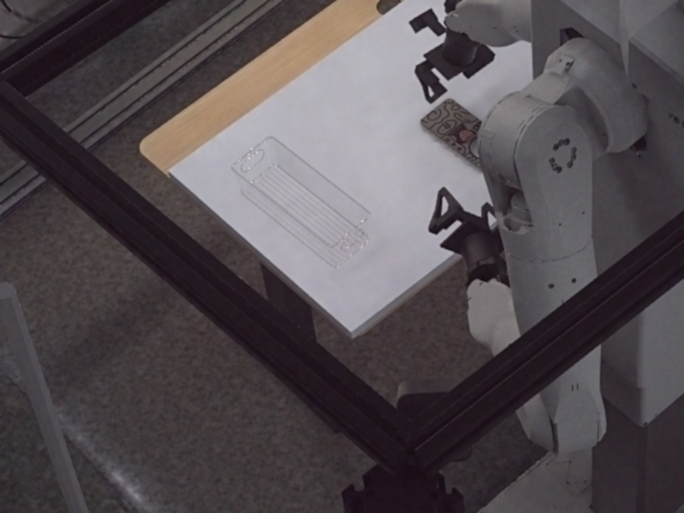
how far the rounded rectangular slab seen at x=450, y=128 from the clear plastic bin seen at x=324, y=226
approximately 0.30 m

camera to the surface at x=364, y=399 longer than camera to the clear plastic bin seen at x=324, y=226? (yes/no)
no

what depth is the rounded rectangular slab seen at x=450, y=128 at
approximately 3.98 m

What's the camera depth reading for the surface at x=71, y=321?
approximately 4.53 m

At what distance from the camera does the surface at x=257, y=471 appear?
approximately 4.29 m

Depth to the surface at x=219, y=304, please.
approximately 2.12 m

